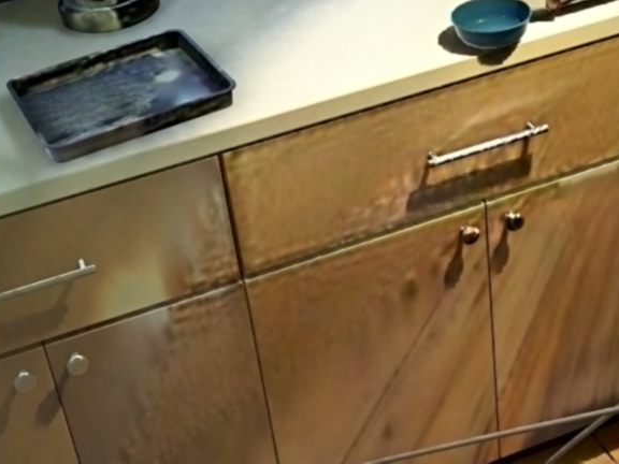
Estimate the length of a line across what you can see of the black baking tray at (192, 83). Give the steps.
Physical span ~ 28.0 cm
Edges: (29, 123), (214, 61)
Apparent span = sqrt((214 - 29)**2 + (123 - 61)**2) = 195 px
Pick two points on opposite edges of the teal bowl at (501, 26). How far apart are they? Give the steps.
Physical span ~ 11.2 cm
Edges: (452, 22), (528, 22)
Apparent span = 528 - 452 = 76 px
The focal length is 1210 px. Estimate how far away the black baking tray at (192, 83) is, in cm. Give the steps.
Distance from the camera = focal length * physical span / apparent span = 1210 * 28.0 / 195 = 173.7 cm
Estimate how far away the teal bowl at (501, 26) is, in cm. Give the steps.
Distance from the camera = focal length * physical span / apparent span = 1210 * 11.2 / 76 = 178.3 cm
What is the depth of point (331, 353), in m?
1.910
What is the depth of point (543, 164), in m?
1.882
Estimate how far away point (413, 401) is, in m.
2.021
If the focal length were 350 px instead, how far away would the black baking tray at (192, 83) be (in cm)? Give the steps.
Distance from the camera = focal length * physical span / apparent span = 350 * 28.0 / 195 = 50.3 cm
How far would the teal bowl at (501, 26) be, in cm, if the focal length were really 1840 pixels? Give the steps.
Distance from the camera = focal length * physical span / apparent span = 1840 * 11.2 / 76 = 271.2 cm
